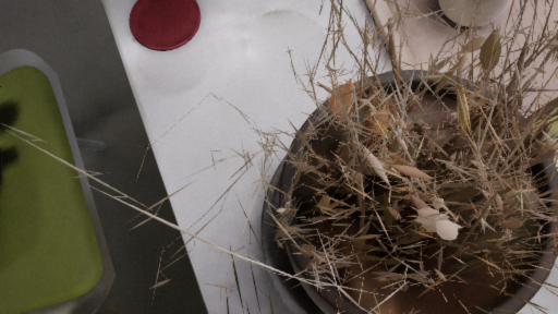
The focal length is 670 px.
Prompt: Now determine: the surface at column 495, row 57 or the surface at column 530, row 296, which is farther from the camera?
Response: the surface at column 530, row 296

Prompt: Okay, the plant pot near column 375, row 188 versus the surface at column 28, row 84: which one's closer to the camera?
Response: the plant pot near column 375, row 188

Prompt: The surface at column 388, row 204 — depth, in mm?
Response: about 466 mm

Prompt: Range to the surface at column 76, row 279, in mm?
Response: about 996 mm

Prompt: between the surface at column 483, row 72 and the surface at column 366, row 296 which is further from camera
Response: the surface at column 366, row 296

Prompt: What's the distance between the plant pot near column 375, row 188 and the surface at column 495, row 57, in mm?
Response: about 258 mm

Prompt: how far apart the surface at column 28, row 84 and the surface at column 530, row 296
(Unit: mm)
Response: about 886 mm

